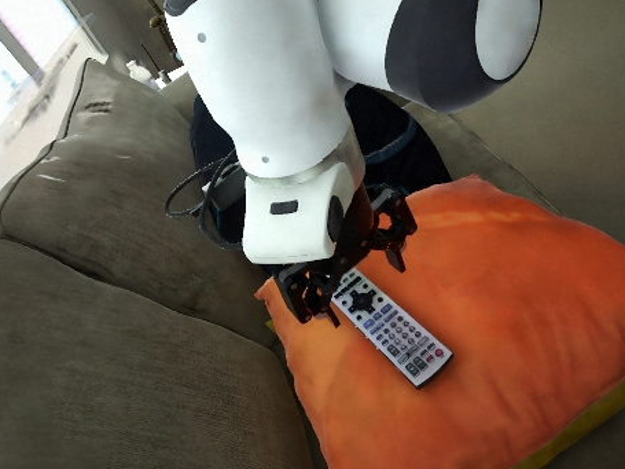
distance from camera to point (440, 4)? Reply in plain English. From the viewpoint of this photo, point (440, 4) is 22.7 centimeters away.
Find the depth of point (231, 292). Reply in plain English. From the lens, point (231, 292) is about 76.1 centimeters away.
Please determine how far apart the silver grey remote at pixel (403, 341) and point (280, 184) are. Reply in plain English. Going straight from the silver grey remote at pixel (403, 341) to point (280, 184) covers 24.5 centimeters.
what is distance of the silver grey remote at pixel (403, 341) to the camera
Reply in plain English. Looking through the camera, the silver grey remote at pixel (403, 341) is about 48.2 centimeters away.
From where this photo was taken, how far away is point (502, 275)? Reply in plain English. Point (502, 275) is at a depth of 50.3 centimeters.
